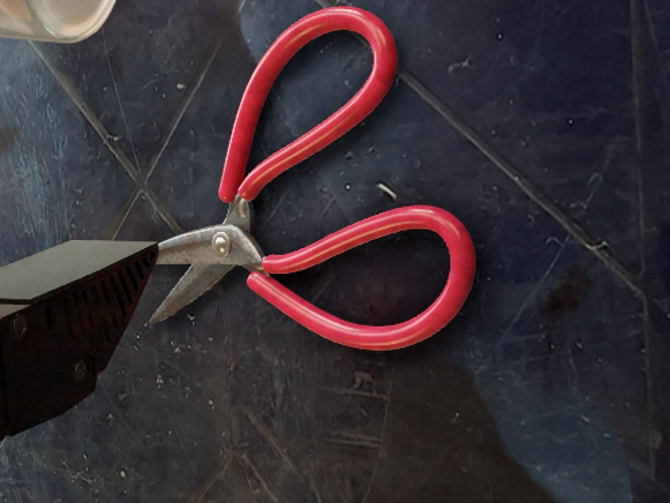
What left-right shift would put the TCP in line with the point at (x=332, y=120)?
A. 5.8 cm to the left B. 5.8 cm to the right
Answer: B.
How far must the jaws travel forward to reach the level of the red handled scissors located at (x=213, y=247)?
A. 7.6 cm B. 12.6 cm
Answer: A.
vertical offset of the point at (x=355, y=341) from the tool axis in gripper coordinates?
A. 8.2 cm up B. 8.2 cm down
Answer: B.
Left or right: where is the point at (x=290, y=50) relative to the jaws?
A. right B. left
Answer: A.
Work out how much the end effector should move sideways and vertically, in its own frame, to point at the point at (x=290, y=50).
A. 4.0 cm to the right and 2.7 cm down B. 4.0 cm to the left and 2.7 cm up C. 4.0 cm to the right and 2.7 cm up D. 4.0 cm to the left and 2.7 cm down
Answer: C.
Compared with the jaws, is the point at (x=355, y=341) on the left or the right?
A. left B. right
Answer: B.
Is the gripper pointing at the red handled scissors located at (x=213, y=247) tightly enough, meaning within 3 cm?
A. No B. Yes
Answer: A.
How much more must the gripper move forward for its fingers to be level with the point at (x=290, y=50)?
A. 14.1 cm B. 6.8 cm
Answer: B.
